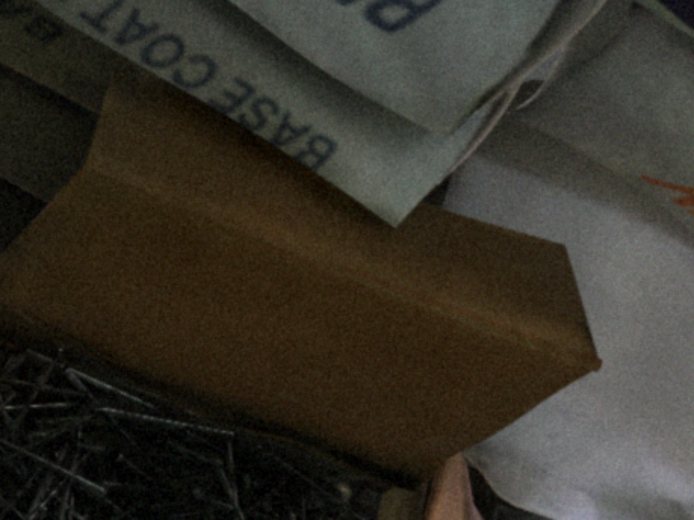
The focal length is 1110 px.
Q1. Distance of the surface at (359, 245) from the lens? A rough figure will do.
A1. 43cm.

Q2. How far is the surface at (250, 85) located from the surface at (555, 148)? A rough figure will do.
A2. 25cm.

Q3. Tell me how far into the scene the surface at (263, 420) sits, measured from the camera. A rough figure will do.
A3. 54cm.

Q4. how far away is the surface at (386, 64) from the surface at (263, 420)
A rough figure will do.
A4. 24cm.

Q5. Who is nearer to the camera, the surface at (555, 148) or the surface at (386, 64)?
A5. The surface at (386, 64).

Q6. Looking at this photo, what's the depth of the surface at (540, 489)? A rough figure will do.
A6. 59cm.

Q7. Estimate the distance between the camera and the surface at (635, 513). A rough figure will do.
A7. 60cm.

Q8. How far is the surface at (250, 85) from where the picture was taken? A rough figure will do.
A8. 40cm.

